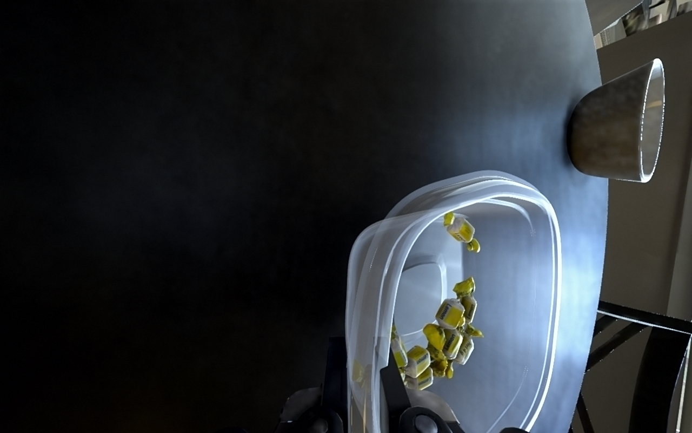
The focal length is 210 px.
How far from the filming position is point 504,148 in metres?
0.253

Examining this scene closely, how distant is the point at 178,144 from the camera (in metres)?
0.104

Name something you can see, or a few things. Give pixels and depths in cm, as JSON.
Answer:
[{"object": "sweet", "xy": [448, 321], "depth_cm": 15.9}, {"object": "chair", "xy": [669, 335], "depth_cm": 48.5}]

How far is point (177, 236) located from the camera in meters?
0.106

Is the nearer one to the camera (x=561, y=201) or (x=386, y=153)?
(x=386, y=153)

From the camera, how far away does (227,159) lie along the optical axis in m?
0.115

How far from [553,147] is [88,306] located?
0.512 meters

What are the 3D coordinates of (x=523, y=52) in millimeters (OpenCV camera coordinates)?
(218, -202, 257)

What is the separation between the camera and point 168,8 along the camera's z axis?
98 millimetres

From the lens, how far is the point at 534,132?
0.945ft

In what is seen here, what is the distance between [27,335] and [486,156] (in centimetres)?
34.5

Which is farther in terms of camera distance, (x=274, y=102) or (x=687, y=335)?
(x=687, y=335)

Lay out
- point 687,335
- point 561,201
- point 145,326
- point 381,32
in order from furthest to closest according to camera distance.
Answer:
point 687,335
point 561,201
point 381,32
point 145,326

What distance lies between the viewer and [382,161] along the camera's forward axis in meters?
0.165

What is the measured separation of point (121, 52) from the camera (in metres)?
0.092

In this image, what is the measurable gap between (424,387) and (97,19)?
26.7 centimetres

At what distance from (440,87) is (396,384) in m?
0.223

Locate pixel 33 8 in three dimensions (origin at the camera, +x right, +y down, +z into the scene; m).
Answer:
(-0.119, -0.079, 0.080)
